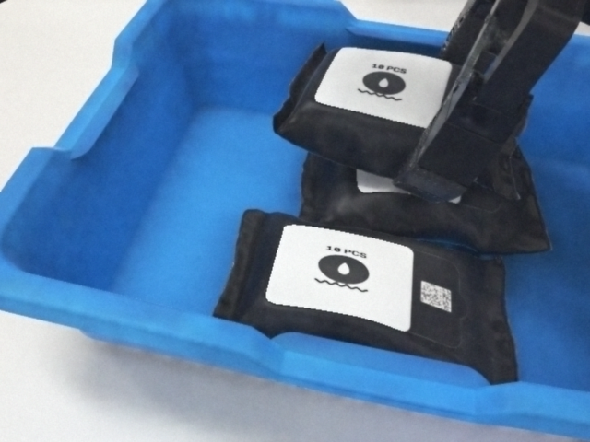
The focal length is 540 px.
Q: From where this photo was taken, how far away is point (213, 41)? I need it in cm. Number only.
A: 35.0
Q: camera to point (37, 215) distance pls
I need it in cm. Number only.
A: 22.5
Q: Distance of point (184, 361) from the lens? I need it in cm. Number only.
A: 25.9
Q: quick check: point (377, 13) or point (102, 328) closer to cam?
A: point (102, 328)
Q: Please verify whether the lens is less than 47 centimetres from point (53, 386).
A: Yes
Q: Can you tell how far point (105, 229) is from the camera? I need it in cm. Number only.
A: 27.3
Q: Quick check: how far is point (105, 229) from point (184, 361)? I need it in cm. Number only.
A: 7.8
